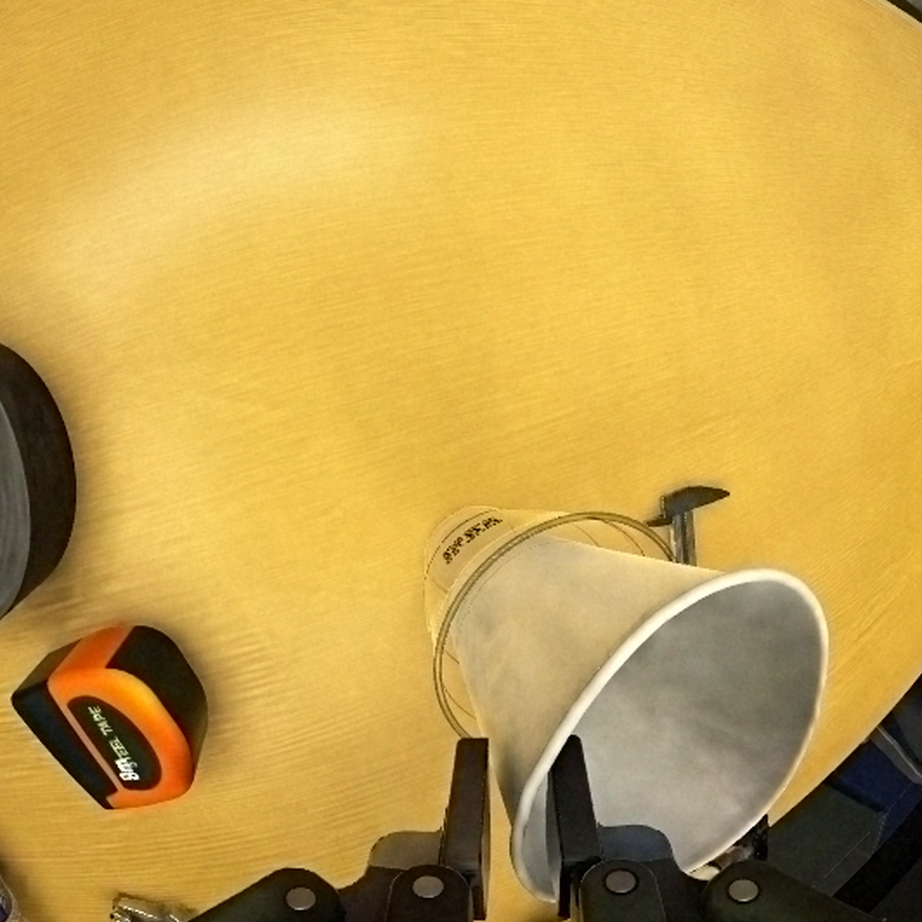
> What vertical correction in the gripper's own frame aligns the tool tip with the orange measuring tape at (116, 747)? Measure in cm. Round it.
7 down
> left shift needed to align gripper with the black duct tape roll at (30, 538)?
Yep
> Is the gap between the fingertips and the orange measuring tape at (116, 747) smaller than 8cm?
Nope
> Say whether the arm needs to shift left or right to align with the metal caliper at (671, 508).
right
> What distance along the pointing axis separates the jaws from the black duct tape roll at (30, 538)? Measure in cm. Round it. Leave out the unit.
4
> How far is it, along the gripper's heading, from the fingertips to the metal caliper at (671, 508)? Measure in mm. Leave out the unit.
193
